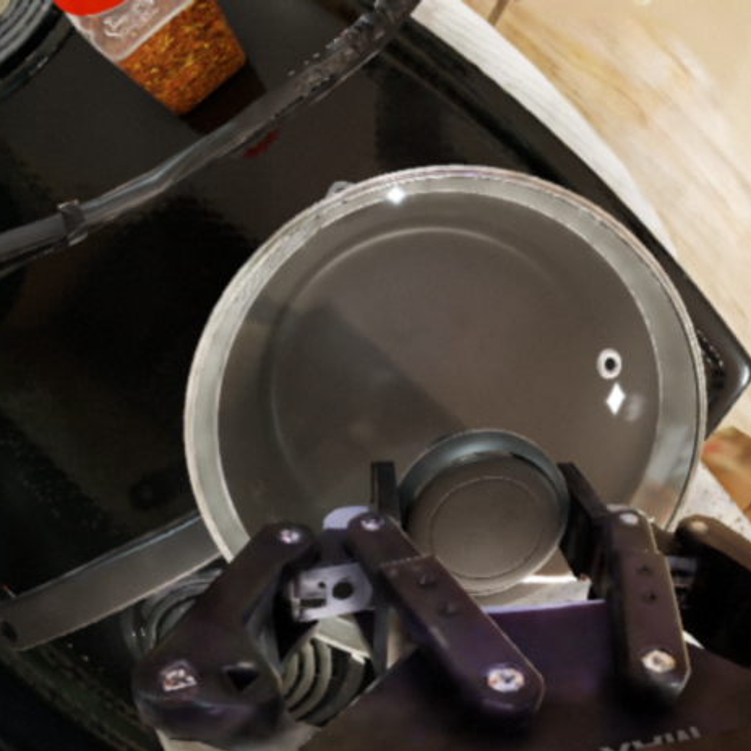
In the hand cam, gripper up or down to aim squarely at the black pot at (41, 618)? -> Down.
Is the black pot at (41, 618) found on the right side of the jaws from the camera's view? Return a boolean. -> False
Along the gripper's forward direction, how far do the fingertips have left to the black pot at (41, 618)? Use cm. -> 3.0 cm.
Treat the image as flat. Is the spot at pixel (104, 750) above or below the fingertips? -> Below.
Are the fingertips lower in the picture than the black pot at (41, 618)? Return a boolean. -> False.
